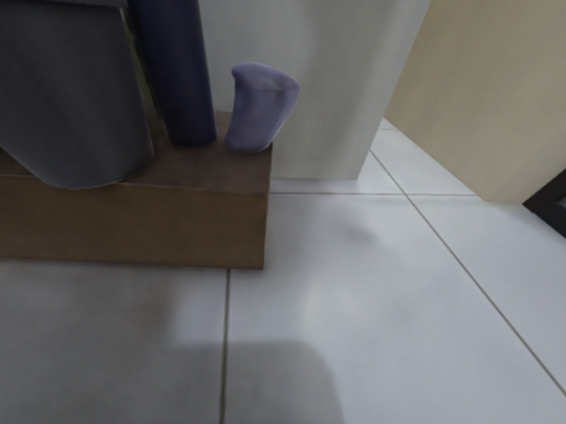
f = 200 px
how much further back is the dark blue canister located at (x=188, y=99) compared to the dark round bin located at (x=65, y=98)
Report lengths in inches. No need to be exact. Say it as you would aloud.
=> four inches
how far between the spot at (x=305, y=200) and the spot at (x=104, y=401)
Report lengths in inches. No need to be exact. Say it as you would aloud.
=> eighteen inches
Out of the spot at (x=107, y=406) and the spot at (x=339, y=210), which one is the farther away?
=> the spot at (x=339, y=210)
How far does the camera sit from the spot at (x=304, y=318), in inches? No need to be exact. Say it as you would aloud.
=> thirteen inches
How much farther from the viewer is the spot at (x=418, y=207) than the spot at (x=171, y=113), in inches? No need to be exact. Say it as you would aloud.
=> eleven inches
